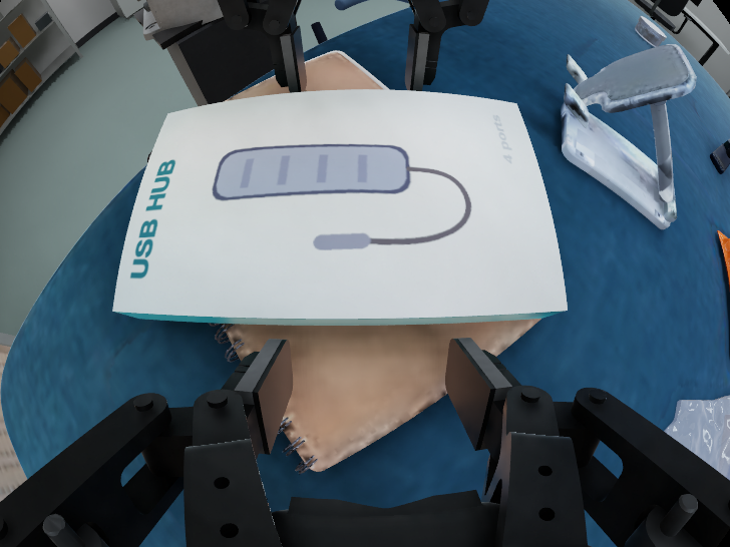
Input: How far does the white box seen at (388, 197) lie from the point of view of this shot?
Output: 11.9 centimeters from the camera.
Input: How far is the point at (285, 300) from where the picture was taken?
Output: Maybe 10.7 centimeters.
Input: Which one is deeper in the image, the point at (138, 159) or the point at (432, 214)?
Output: My answer is the point at (138, 159).
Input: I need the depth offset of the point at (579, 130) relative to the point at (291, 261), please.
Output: About 5.6 centimeters.
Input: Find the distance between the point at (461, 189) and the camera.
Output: The camera is 12.1 centimeters from the point at (461, 189).
